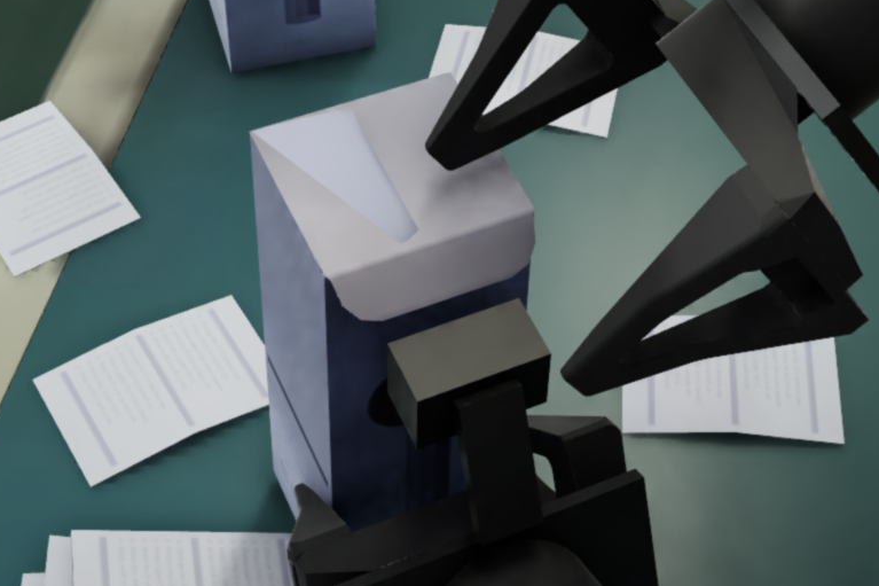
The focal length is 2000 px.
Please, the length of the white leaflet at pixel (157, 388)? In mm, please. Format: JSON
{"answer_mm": 84}
